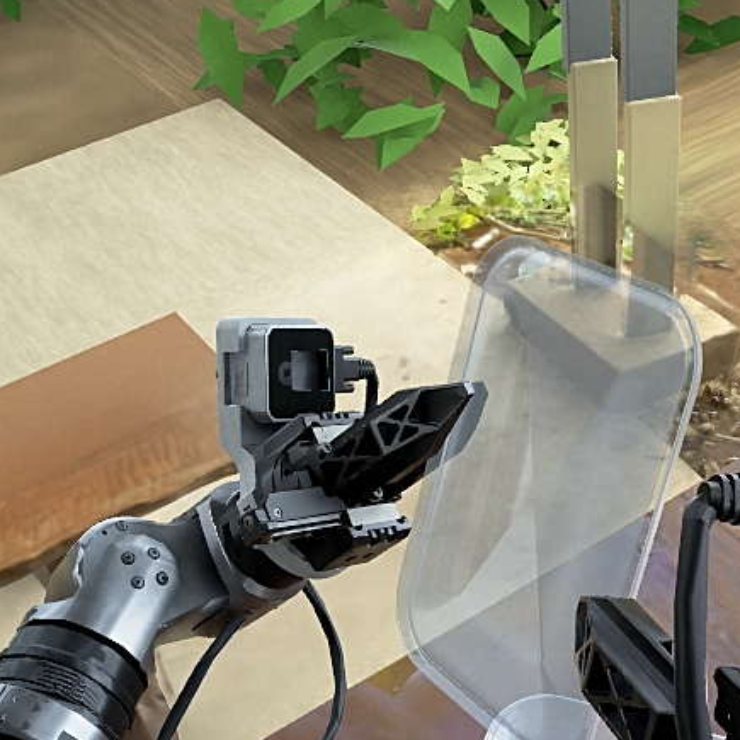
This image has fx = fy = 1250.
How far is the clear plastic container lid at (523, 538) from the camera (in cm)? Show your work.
Actual span ≈ 17.9 cm
Opposite edges: (471, 716), (605, 265)
Span in the image = √((605 − 471)² + (716 − 265)²) = 470 px
Distance from the camera = focal length × actual span / span in the image = 1250 × 17.9 / 470 = 47.6 cm
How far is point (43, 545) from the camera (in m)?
1.21
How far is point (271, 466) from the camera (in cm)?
52.3
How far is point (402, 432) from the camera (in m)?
0.49
